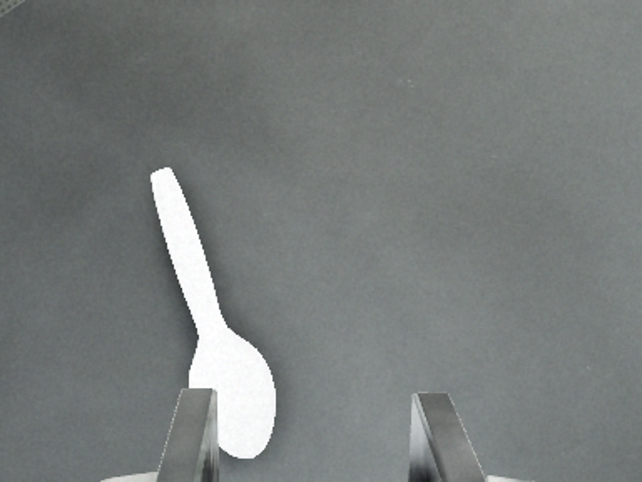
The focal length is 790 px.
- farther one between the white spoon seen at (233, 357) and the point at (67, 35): the point at (67, 35)
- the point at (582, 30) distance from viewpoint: 17.2 inches
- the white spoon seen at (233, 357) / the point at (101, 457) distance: 2.4 inches
